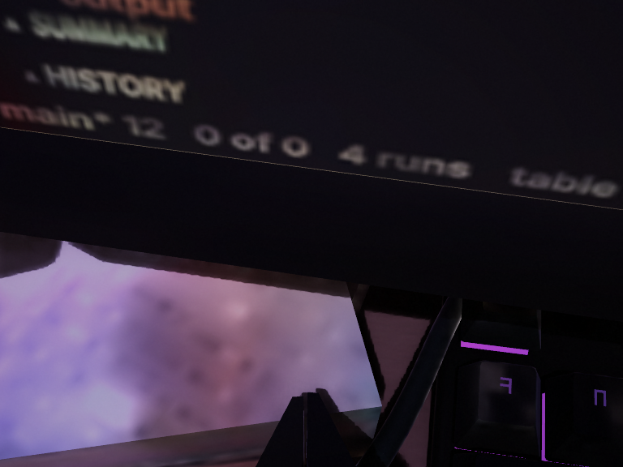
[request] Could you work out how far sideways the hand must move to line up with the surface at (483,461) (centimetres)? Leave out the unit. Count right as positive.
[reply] 3.5
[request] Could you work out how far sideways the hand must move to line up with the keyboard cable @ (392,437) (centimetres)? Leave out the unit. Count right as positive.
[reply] 1.6
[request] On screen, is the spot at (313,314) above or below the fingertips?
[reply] above
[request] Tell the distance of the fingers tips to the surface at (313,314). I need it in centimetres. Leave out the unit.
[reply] 2.3
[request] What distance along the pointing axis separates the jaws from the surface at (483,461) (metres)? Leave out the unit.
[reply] 0.010
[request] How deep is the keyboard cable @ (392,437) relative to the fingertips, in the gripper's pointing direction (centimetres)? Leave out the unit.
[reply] 1.1
